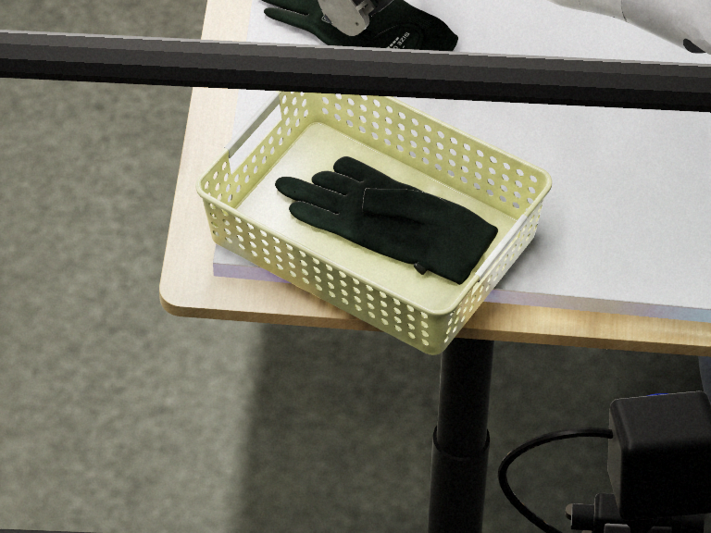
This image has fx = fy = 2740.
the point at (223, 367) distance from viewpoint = 10.9 feet.
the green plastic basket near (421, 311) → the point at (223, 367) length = 2.8 feet.
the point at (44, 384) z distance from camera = 10.9 feet.
